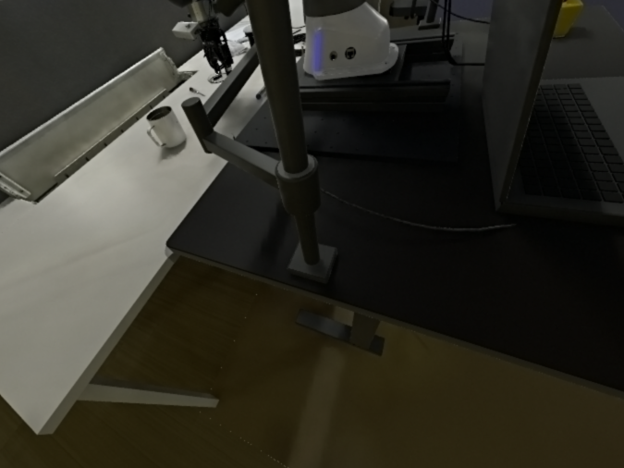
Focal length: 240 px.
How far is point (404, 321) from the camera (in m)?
0.284
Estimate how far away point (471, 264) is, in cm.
30.7
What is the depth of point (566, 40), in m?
0.568
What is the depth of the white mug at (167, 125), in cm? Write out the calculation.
Actual size ≈ 10.4 cm
Endpoints: (148, 136), (178, 120)
Size in the image = √((178 − 148)² + (136 − 120)²) = 34 px
Depth = focal length × actual size / size in the image = 240 × 10.4 / 34 = 73.4 cm
